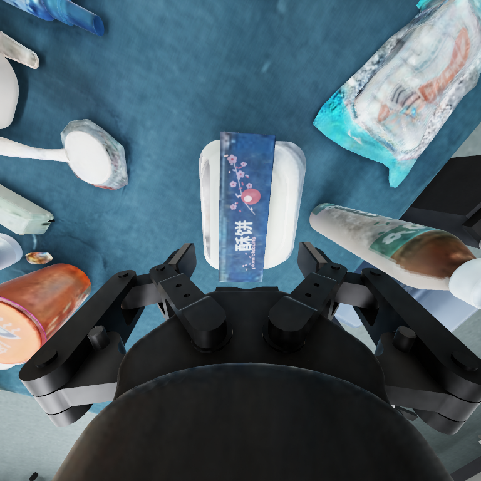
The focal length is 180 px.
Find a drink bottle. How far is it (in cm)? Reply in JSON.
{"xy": [384, 249], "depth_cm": 16.4}
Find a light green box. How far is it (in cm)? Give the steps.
Location: (17, 213)
Opposite edges: (11, 231), (28, 200)
Size in the image = sqrt((28 - 11)^2 + (231 - 200)^2) = 35 px
Physical size ≈ 5.3 cm
Distance = focal length * physical size / size in the image = 180 * 5.3 / 35 = 27.3 cm
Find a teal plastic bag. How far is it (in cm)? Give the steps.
Location: (355, 118)
Opposite edges: (378, 49), (454, 108)
Size in the image = sqrt((454 - 378)^2 + (108 - 49)^2) = 96 px
Physical size ≈ 13.5 cm
Distance = focal length * physical size / size in the image = 180 * 13.5 / 96 = 25.3 cm
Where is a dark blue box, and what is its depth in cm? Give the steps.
Location: (242, 192)
Opposite edges: (246, 281), (248, 133)
Size in the image = sqrt((248 - 246)^2 + (281 - 133)^2) = 148 px
Physical size ≈ 17.3 cm
Distance = focal length * physical size / size in the image = 180 * 17.3 / 148 = 21.0 cm
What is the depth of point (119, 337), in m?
0.071
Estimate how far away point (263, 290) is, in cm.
8.8
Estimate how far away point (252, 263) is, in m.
0.233
